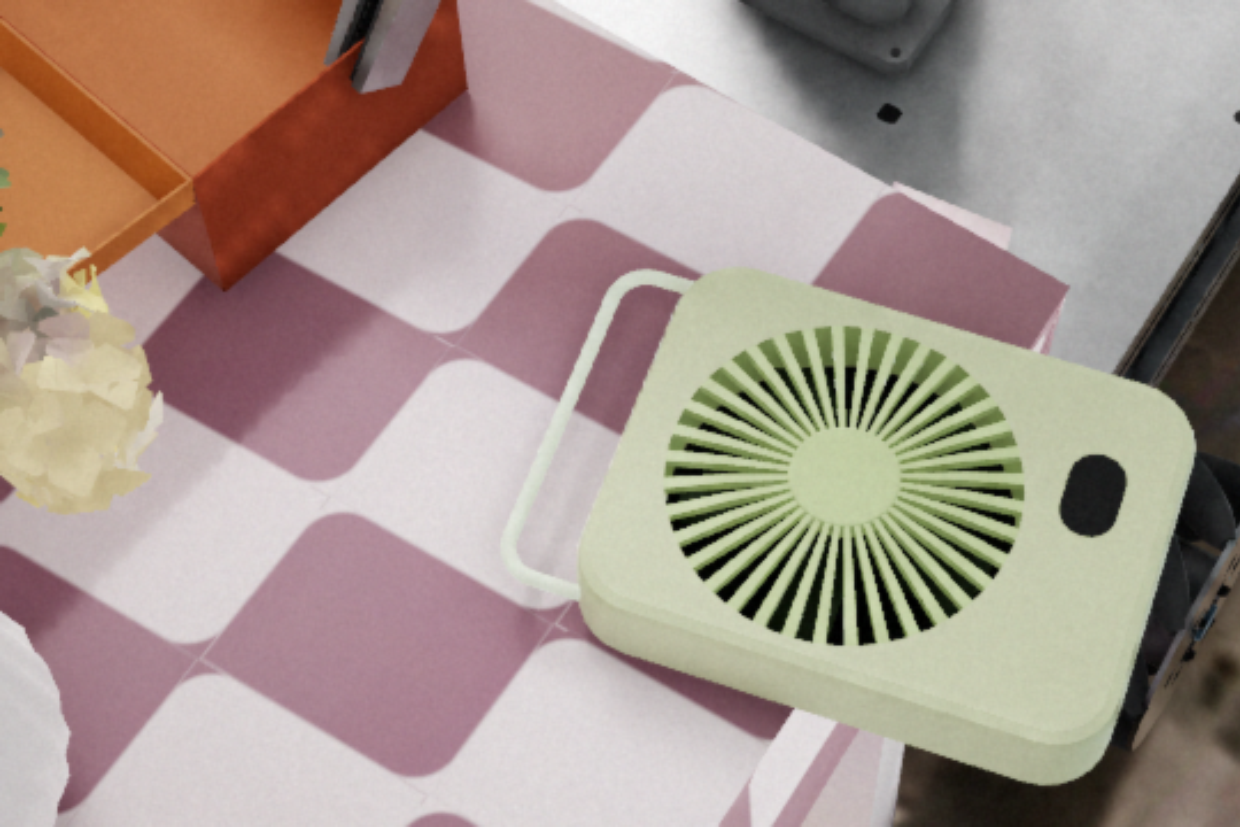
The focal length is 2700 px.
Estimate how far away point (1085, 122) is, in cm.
149.3
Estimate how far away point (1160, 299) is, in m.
1.445
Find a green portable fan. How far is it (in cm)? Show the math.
Position in the image: (903, 465)
Edges: (785, 705), (909, 314)
Size in the image = sqrt((909 - 785)^2 + (705 - 314)^2) = 410 px
True size: about 13.6 cm
Depth = focal length * true size / size in the image = 2700 * 13.6 / 410 = 89.6 cm
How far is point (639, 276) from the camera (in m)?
0.906
